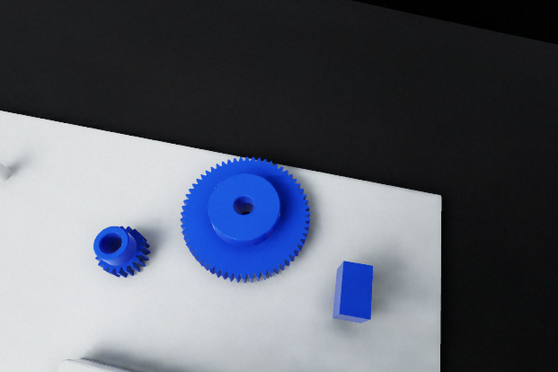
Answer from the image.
The large blue gear located at (x=231, y=257) is roughly 62 mm across.
The physical width of the small blue gear located at (x=113, y=258) comes out to 27 mm.
The small blue gear located at (x=113, y=258) and the large blue gear located at (x=231, y=257) sit about 50 mm from each other.
